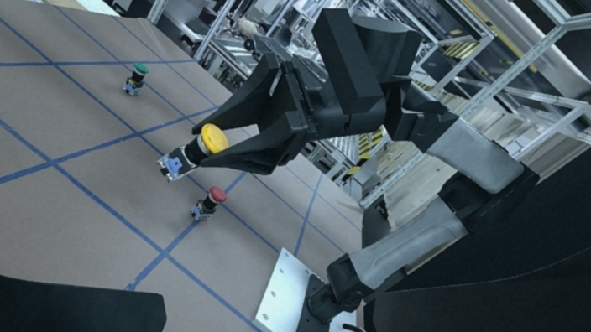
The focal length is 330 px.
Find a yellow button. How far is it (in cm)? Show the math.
Pixel: (189, 153)
Edge pixels: (162, 173), (222, 132)
Size in pixels = sqrt((222 - 162)^2 + (173 - 132)^2) = 73 px
True size: about 8.5 cm
Distance = focal length * true size / size in pixels = 330 * 8.5 / 73 = 38.4 cm
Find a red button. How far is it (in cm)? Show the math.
Pixel: (214, 198)
Edge pixels: (194, 218), (223, 190)
Size in pixels = sqrt((223 - 194)^2 + (218 - 190)^2) = 40 px
True size: about 8.5 cm
Distance = focal length * true size / size in pixels = 330 * 8.5 / 40 = 70.1 cm
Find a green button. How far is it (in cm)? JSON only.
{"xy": [137, 84], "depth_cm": 83.8}
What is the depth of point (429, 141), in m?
0.394
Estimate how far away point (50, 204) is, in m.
0.493
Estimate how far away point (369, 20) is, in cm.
32.8
